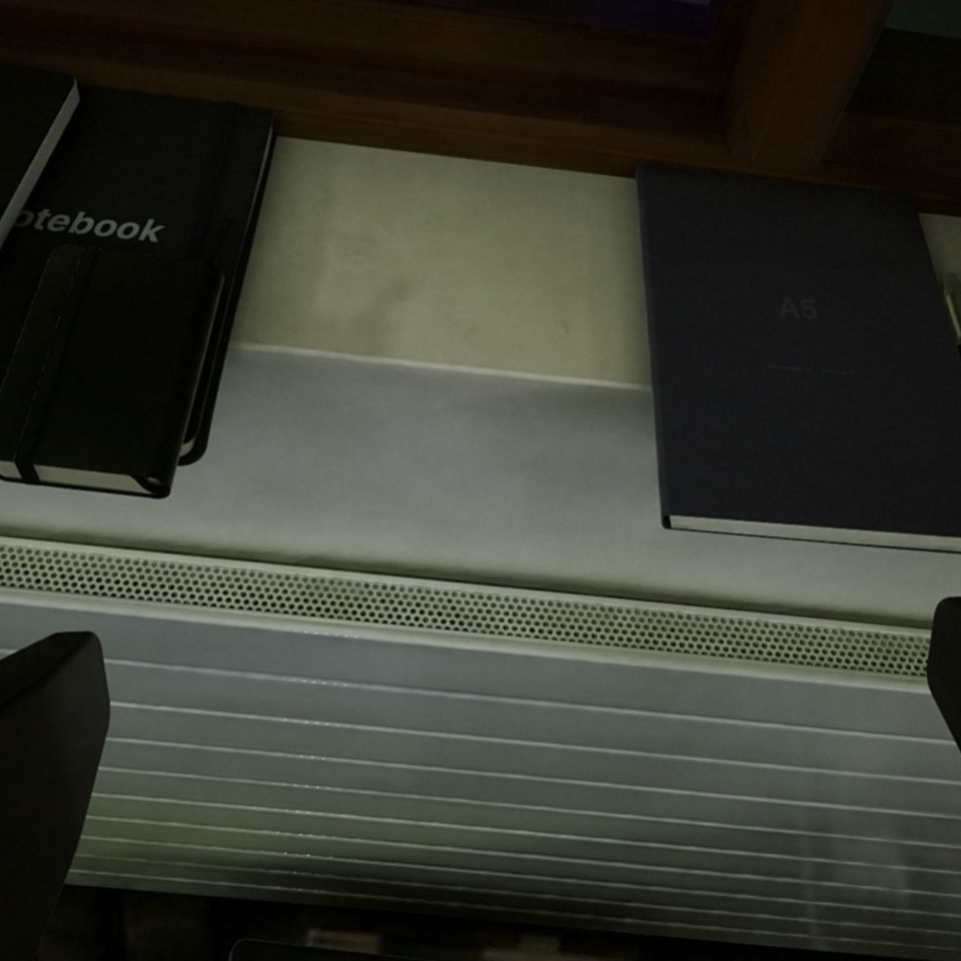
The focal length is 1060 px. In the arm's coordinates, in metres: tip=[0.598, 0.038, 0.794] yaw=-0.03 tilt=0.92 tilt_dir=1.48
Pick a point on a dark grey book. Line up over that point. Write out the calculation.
Dark grey book: pixel (845, 294)
Where the gripper would land: below the picture
Error right in the picture ~ 0.210 m
Error up in the picture ~ 0.288 m
Picture right, in the arm's axes = (cos(yaw), sin(yaw)) = (cos(-0.03), sin(-0.03)) = (1.000, -0.030)
Picture up, in the arm's axes = (-sin(yaw), cos(yaw)) = (0.030, 1.000)
Move = error right * picture right + error up * picture up = 0.210 * (1.000, -0.030) + 0.288 * (0.030, 1.000) = (0.219, 0.282) m
Goal = tip + move = (0.598, 0.038) + (0.219, 0.282) = (0.817, 0.320) m
Distance to move = sqrt(0.219**2 + 0.282**2) = 0.357 m
Lined up before the move (within 0.02 m)? 0.357 >= 0.02, so no
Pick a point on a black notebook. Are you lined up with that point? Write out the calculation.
Black notebook: pixel (90, 317)
Where the gripper would land: below the picture
Error right in the picture ~ -0.120 m
Error up in the picture ~ 0.242 m
Picture right, in the arm's axes = (cos(yaw), sin(yaw)) = (cos(-0.03), sin(-0.03)) = (1.000, -0.030)
Picture up, in the arm's axes = (-sin(yaw), cos(yaw)) = (0.030, 1.000)
Move = error right * picture right + error up * picture up = -0.120 * (1.000, -0.030) + 0.242 * (0.030, 1.000) = (-0.113, 0.246) m
Goal = tip + move = (0.598, 0.038) + (-0.113, 0.246) = (0.485, 0.284) m
Distance to move = sqrt((-0.113)**2 + 0.246**2) = 0.271 m
Lined up (within 0.02 m)? 0.271 >= 0.02, so no
